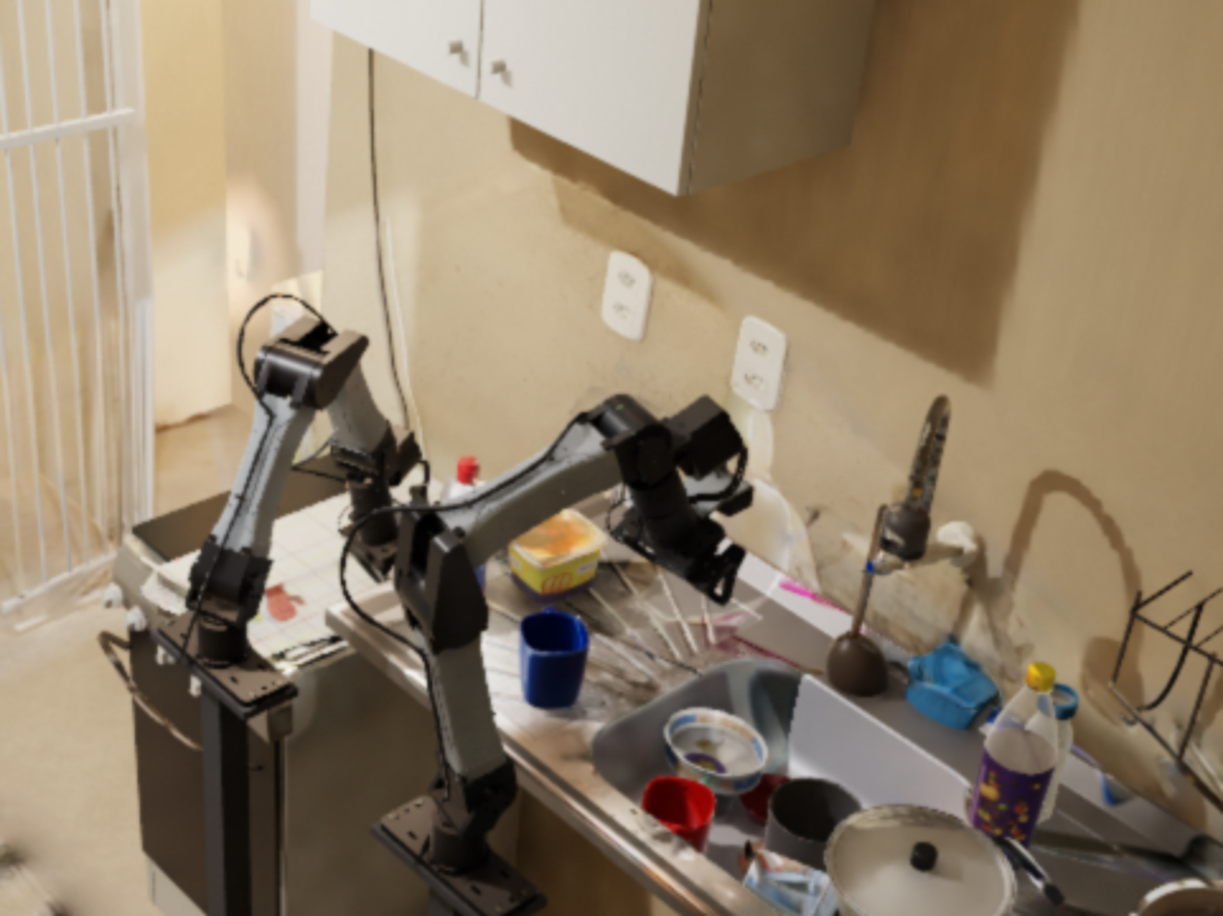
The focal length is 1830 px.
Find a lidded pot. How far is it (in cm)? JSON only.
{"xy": [952, 881], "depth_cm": 184.6}
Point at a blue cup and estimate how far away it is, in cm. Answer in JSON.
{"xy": [563, 678], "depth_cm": 225.4}
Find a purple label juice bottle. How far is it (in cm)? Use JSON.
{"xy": [1023, 762], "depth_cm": 201.0}
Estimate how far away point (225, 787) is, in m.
2.380
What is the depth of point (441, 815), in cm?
199.1
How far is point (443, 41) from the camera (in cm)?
224.6
